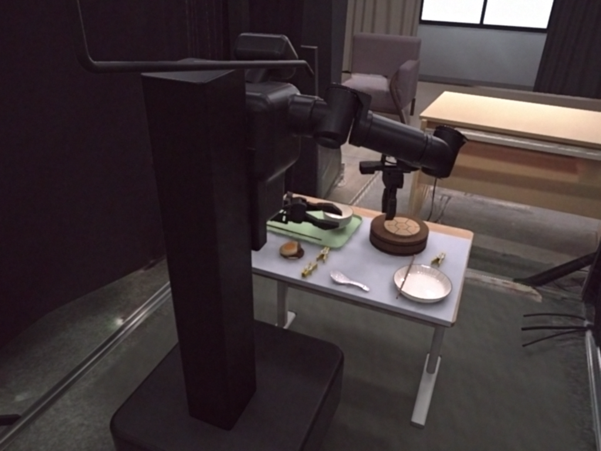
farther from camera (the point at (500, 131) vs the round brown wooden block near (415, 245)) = the point at (500, 131)
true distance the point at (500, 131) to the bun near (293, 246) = 5.3 ft
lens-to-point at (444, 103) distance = 10.1 ft
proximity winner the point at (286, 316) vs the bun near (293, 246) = the bun near (293, 246)
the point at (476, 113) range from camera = 9.6 ft
